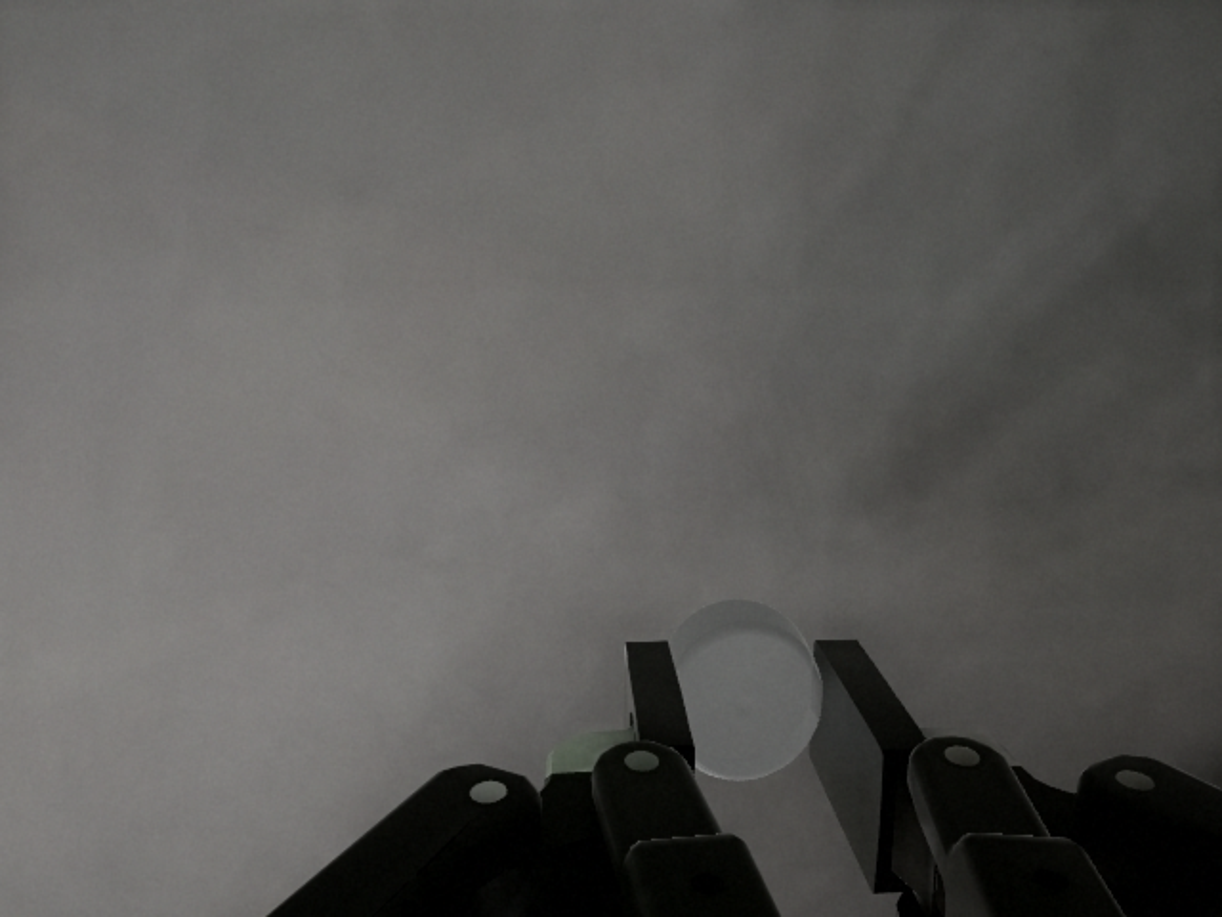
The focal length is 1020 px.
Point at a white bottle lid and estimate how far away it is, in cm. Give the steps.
Location: (720, 650)
Endpoints: (731, 600), (769, 773)
Size in the image = sqrt((769 - 731)^2 + (773 - 600)^2) = 177 px
Real size ≈ 2.9 cm
Distance from the camera = focal length * real size / size in the image = 1020 * 2.9 / 177 = 16.7 cm
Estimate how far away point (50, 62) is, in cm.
16.8
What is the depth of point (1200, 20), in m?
0.18
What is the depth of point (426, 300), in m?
0.18
